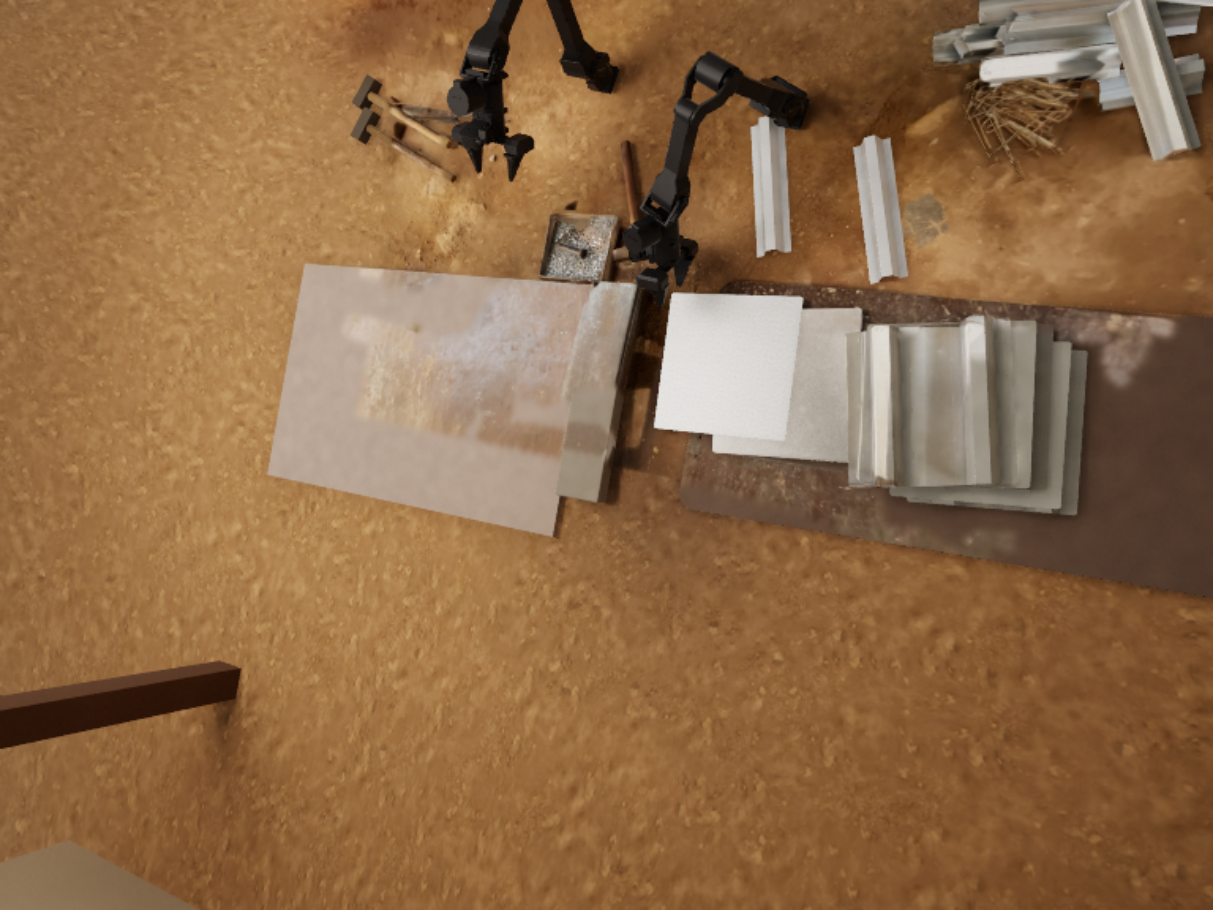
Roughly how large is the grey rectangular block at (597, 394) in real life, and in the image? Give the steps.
Actual size ≈ 51.6 cm
Opposite edges: (580, 498), (617, 282)
Apparent size = √((617 − 580)² + (498 − 282)²) = 219 px
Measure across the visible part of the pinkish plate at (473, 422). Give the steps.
Actual size ≈ 61.5 cm
Opposite edges: (411, 505), (450, 274)
Apparent size = √((450 − 411)² + (505 − 274)²) = 234 px
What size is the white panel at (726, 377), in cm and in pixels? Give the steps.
Actual size ≈ 31.3 cm
Opposite edges: (719, 434), (737, 295)
Apparent size = √((737 − 719)² + (434 − 295)²) = 140 px
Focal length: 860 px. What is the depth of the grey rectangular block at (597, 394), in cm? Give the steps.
Distance = focal length × actual size ÷ apparent size = 860 × 51.6 ÷ 219 = 202.6 cm
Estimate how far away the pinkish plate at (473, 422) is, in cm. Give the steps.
Distance = focal length × actual size ÷ apparent size = 860 × 61.5 ÷ 234 = 226.0 cm
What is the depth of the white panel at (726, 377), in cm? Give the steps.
Distance = focal length × actual size ÷ apparent size = 860 × 31.3 ÷ 140 = 192.3 cm
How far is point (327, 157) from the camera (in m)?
2.51
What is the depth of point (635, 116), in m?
2.10
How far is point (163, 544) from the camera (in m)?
2.66
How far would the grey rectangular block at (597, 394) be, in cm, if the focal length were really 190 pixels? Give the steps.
Distance = focal length × actual size ÷ apparent size = 190 × 51.6 ÷ 219 = 44.8 cm
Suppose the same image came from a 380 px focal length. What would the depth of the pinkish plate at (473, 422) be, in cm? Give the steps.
Distance = focal length × actual size ÷ apparent size = 380 × 61.5 ÷ 234 = 99.9 cm
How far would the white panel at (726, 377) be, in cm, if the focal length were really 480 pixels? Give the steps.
Distance = focal length × actual size ÷ apparent size = 480 × 31.3 ÷ 140 = 107.3 cm
